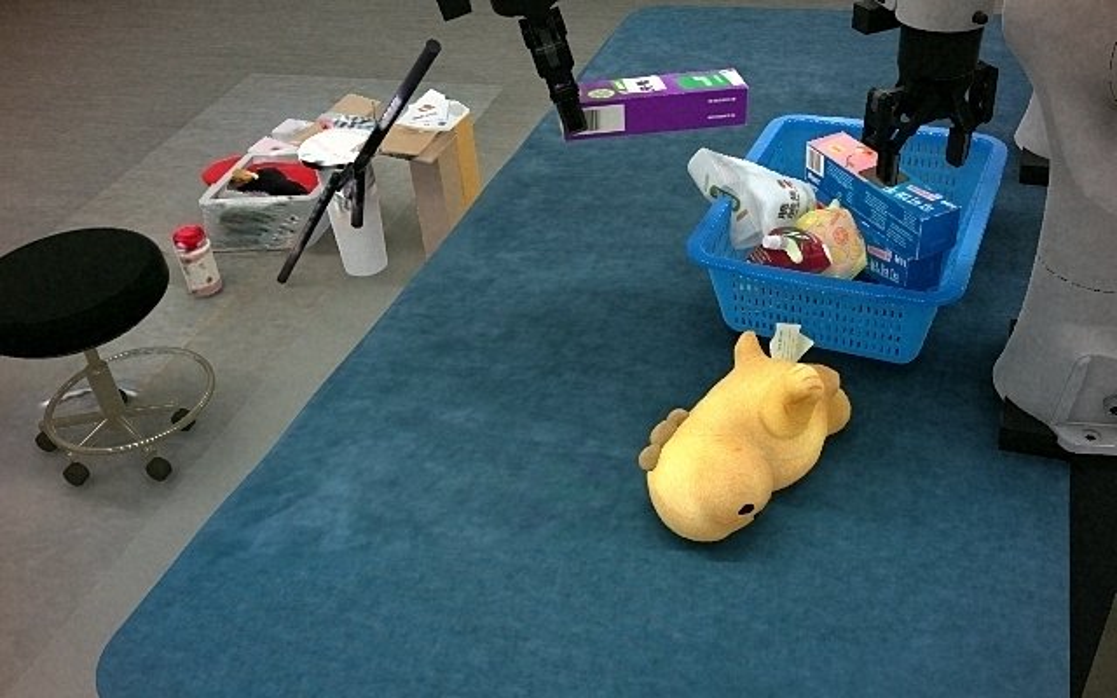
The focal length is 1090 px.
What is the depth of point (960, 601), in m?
0.847
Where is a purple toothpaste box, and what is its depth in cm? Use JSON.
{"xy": [664, 102], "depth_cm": 102.1}
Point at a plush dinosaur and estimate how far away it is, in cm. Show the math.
Location: (726, 445)
Endpoints: (665, 521), (810, 364)
Apparent size = √((810 - 665)² + (521 - 364)²) = 214 px
Actual size ≈ 17.5 cm
Distance from the camera = focal length × actual size / apparent size = 1090 × 17.5 / 214 = 89.1 cm
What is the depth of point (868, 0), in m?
1.074
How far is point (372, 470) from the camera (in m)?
1.025
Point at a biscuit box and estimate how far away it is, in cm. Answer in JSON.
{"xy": [847, 161], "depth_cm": 121.3}
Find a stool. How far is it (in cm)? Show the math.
Location: (126, 267)
Endpoints: (55, 233), (154, 479)
Apparent size = √((154 - 55)² + (479 - 233)²) = 265 px
Actual size ≈ 51.0 cm
Distance from the camera = focal length × actual size / apparent size = 1090 × 51.0 / 265 = 209.8 cm
